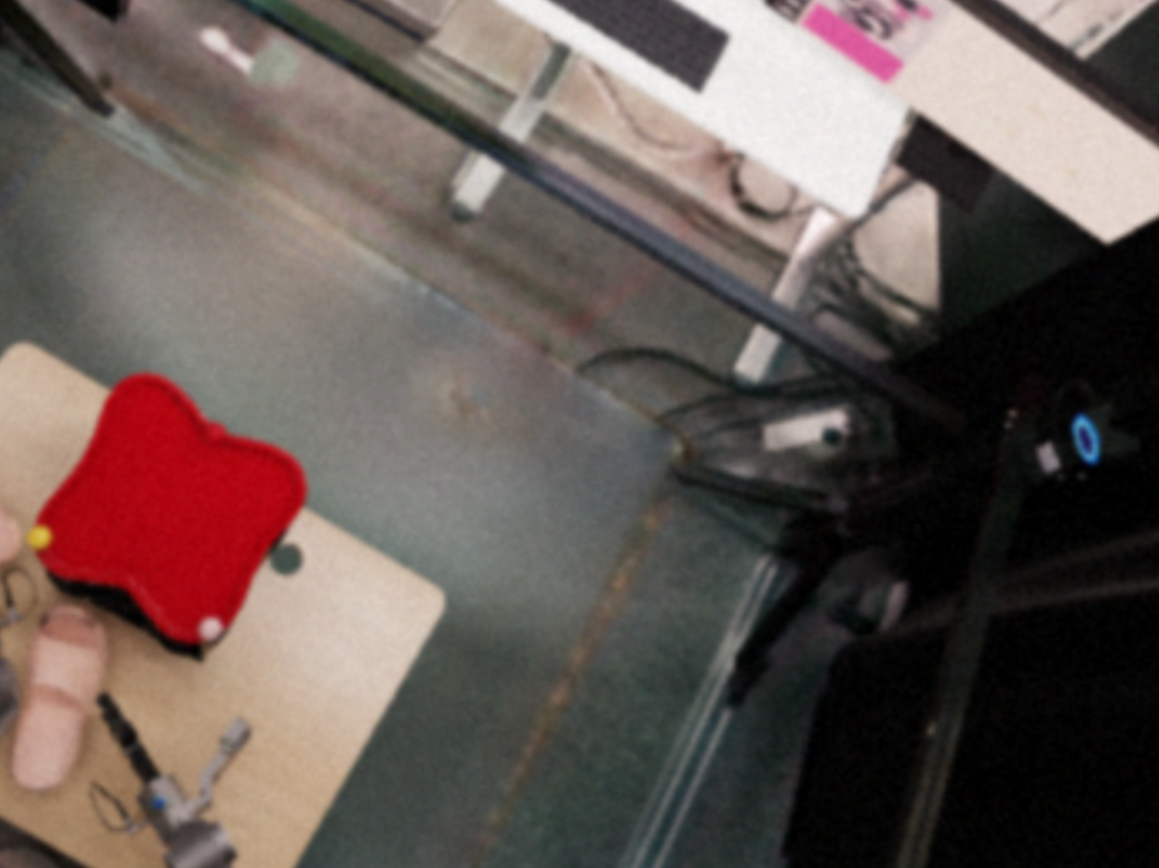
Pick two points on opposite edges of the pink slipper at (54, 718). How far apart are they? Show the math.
Actual size ≈ 25.9 cm
Edges: (40, 790), (77, 607)
Apparent size = √((77 − 40)² + (790 − 607)²) = 187 px
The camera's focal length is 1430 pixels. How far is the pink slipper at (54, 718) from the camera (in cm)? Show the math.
Depth = focal length × actual size / apparent size = 1430 × 25.9 / 187 = 198.1 cm
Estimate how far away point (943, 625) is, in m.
2.753
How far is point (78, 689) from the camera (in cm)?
206.5
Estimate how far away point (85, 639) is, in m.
2.131
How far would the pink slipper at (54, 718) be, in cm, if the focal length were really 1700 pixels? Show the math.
Depth = focal length × actual size / apparent size = 1700 × 25.9 / 187 = 235.5 cm
